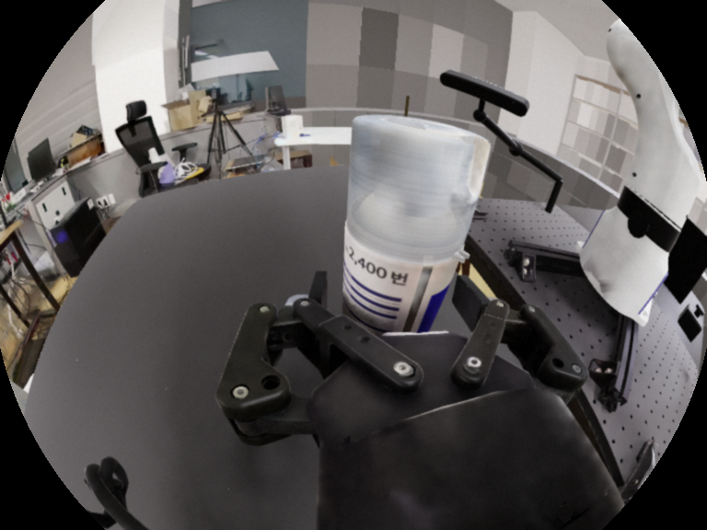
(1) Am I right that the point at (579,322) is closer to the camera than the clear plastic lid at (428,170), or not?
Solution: No
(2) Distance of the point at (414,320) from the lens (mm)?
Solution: 122
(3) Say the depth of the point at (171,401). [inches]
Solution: 6.8
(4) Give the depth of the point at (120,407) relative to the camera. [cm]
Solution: 14.9
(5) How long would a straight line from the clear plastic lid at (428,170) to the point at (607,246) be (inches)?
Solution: 13.5
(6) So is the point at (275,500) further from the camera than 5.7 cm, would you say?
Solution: Yes
